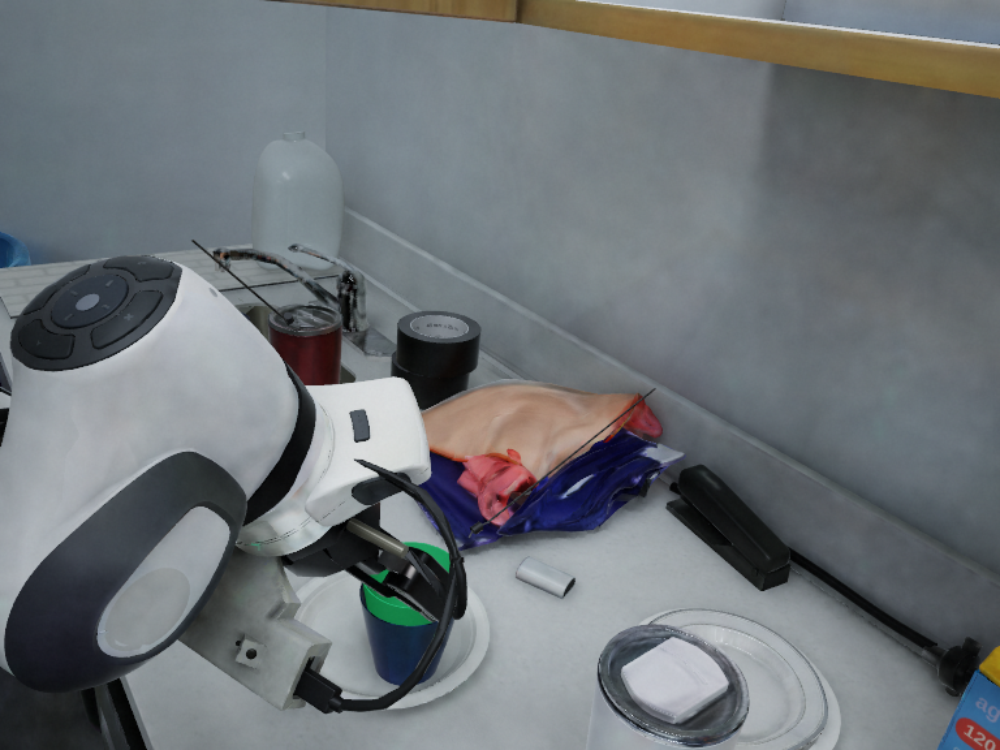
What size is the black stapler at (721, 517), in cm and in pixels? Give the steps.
True size ≈ 15.1 cm
Edges: (678, 480), (789, 577)
Size in pixels = √((789 − 678)² + (577 − 480)²) = 147 px
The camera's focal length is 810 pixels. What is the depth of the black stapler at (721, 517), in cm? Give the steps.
Depth = focal length × true size ÷ size in pixels = 810 × 15.1 ÷ 147 = 83.2 cm
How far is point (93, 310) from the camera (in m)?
0.322
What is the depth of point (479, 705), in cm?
64.5
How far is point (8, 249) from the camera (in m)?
1.612
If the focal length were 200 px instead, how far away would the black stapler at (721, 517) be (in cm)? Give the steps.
Depth = focal length × true size ÷ size in pixels = 200 × 15.1 ÷ 147 = 20.5 cm
